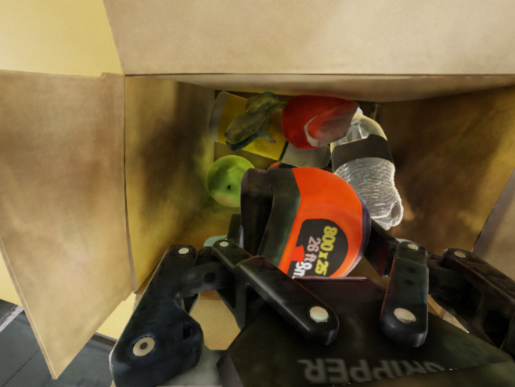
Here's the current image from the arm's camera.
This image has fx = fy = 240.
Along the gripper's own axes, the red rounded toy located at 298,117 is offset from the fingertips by 1.5 centimetres right, 6.8 centimetres up and 9.8 centimetres forward.
